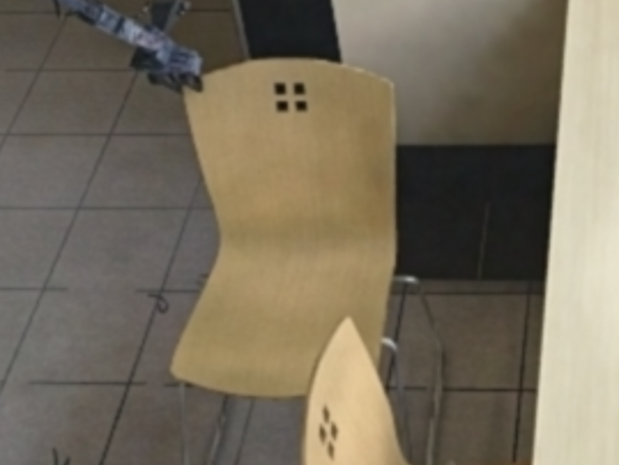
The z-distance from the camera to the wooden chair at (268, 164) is 311 cm.
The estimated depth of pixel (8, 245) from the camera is 400 cm.
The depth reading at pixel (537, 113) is 363 cm.
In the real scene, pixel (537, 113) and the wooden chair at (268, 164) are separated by 83 cm, point to point.
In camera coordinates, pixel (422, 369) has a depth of 346 cm.
